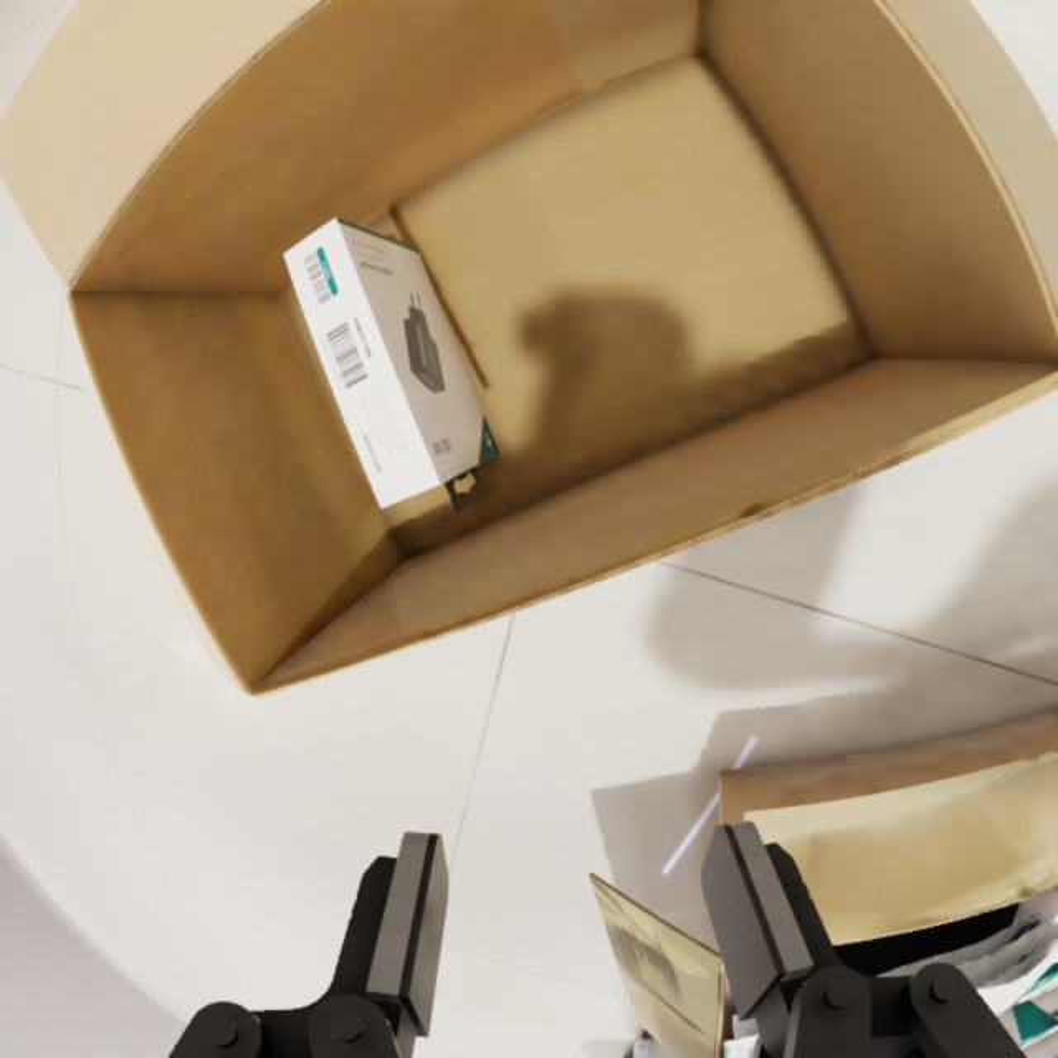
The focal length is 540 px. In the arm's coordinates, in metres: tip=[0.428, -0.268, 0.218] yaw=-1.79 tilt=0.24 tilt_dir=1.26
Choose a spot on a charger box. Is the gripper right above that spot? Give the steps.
Charger box: pixel (390, 359)
Going straight down, the gripper lands at: (644, 514)
Offset right in the image ≈ -0.118 m
Offset up in the image ≈ 0.098 m
Image right, in the arm's axes = (cos(yaw), sin(yaw)) = (cos(-1.79), sin(-1.79)) = (-0.217, -0.976)
Image up, in the arm's axes = (-sin(yaw), cos(yaw)) = (0.976, -0.217)
Move = offset right * image right + offset up * image up = -0.118 * (-0.217, -0.976) + 0.098 * (0.976, -0.217) = (0.121, 0.094) m
New position = tip + move = (0.428, -0.268) + (0.121, 0.094) = (0.549, -0.174) m
Length of the move = sqrt(0.121^2 + 0.094^2) = 0.153 m
Lined up (within 0.02 m)? 0.153 >= 0.02, so no
